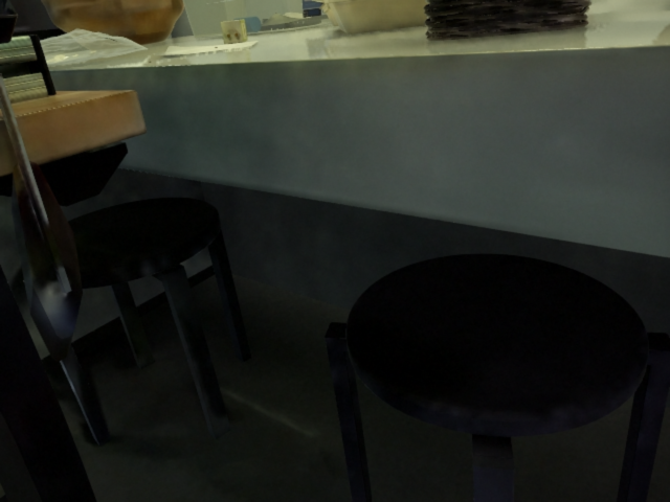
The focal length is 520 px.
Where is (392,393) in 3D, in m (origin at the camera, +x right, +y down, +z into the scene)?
(0.062, 0.156, 0.565)

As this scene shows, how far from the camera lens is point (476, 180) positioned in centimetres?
36.5

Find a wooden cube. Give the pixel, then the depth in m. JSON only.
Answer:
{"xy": [237, 26], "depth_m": 0.767}

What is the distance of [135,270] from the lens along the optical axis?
0.879m

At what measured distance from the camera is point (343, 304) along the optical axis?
147.5 cm

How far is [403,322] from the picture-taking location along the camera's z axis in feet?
2.209

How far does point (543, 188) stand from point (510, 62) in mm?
83

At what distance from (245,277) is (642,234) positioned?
1487 mm

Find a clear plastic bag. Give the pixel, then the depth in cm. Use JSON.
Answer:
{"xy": [80, 42], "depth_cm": 70.9}

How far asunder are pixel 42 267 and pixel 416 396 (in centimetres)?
38.5

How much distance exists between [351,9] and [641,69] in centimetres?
41.3

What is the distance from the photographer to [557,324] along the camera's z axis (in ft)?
2.077

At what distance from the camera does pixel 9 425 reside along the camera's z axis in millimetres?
555

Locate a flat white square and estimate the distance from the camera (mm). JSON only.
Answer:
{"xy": [179, 49], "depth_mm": 718}

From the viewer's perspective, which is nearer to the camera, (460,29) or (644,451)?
(460,29)

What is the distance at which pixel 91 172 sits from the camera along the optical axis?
35.6cm

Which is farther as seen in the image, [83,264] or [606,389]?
[83,264]

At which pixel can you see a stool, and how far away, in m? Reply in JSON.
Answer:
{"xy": [593, 354], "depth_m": 0.577}

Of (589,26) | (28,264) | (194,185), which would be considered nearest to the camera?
(28,264)

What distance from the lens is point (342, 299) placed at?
146.9cm

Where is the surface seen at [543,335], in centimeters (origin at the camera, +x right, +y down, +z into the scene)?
(24.9, 10.1, 61.7)
